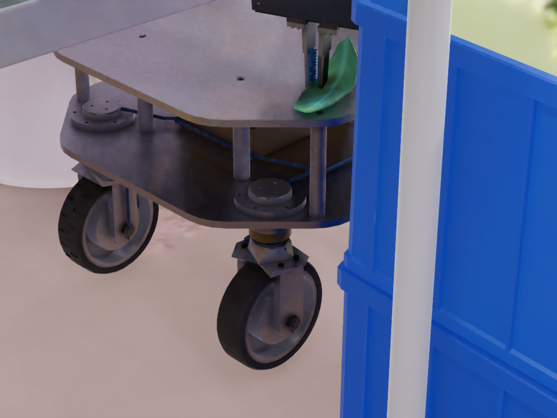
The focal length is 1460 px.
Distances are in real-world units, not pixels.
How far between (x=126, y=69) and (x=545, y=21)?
0.67 metres

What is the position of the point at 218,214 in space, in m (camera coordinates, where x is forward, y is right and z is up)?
(1.851, -0.076, -0.007)

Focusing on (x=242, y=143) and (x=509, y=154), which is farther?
(x=242, y=143)

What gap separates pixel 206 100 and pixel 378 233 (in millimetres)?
346

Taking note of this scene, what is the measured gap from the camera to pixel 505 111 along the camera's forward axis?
1.37 m

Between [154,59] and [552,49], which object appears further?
[154,59]

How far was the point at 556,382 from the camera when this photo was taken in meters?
1.43

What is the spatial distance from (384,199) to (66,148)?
61.7 centimetres

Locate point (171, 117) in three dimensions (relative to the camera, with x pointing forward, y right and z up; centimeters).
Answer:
(207.2, -15.2, 13.0)

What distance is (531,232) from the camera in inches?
54.96

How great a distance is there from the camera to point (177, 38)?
6.495 ft

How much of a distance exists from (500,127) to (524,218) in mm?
90

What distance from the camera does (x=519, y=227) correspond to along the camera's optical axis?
4.592 ft

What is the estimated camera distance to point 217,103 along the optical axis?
1806 mm

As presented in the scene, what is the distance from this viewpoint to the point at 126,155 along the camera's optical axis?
78.33 inches

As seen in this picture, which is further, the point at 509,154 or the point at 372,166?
the point at 372,166

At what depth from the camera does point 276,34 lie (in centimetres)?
199.5

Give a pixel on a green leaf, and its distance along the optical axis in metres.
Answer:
(347, 61), 1.839 metres
